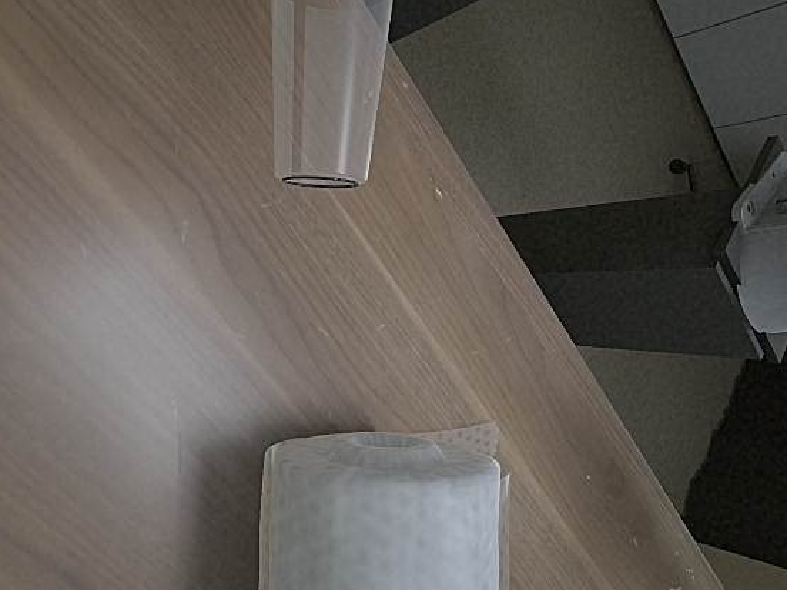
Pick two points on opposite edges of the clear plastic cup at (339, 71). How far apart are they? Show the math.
Actual span ≈ 6.0 cm
Endpoints: (272, 71), (382, 71)
Apparent span = 382 - 272 = 110 px
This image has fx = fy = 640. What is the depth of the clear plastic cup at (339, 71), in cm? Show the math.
Distance = focal length · actual span / apparent span = 640 · 6.0 / 110 = 34.9 cm
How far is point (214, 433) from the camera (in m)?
0.344
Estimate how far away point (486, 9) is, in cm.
182.8
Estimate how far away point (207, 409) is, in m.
0.342
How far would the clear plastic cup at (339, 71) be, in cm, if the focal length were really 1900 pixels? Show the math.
Distance = focal length · actual span / apparent span = 1900 · 6.0 / 110 = 103.6 cm
